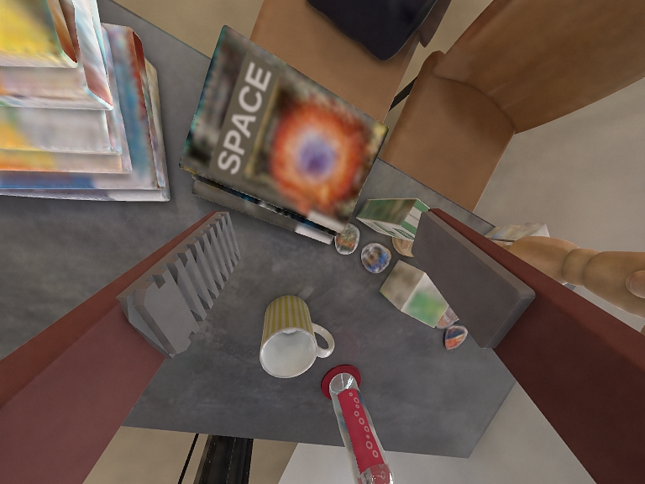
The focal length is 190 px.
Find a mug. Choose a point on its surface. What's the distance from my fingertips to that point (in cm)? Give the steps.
Where the fingertips would meet: at (325, 233), depth ≈ 7.5 cm
Mug: at (287, 349), depth ≈ 31.8 cm
Ahead = object depth − fingertip depth = 31.8 − 7.5 = 24.3 cm
Right of the fingertips ≈ -5.8 cm
Down from the fingertips ≈ 18.0 cm
Straight-line distance = √(ahead² + right² + down²) = √(24.3² + (-5.8)² + 18.0²) = 30.8 cm
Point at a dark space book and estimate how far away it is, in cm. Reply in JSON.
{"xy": [324, 145], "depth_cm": 26.2}
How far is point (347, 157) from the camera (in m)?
0.271
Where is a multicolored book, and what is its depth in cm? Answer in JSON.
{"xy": [121, 46], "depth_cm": 20.9}
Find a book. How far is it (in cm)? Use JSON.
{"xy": [65, 165], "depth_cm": 20.6}
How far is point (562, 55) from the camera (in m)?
0.516
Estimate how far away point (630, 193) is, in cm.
48.4
